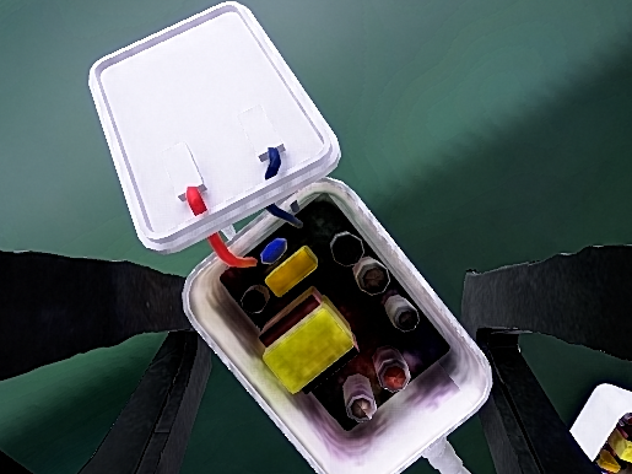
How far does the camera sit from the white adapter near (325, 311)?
The camera is 0.076 metres from the white adapter near (325, 311).
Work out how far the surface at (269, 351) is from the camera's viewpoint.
Depth: 0.076 metres.
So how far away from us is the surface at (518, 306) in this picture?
It's 0.061 metres away.
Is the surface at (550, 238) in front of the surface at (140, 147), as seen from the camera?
no
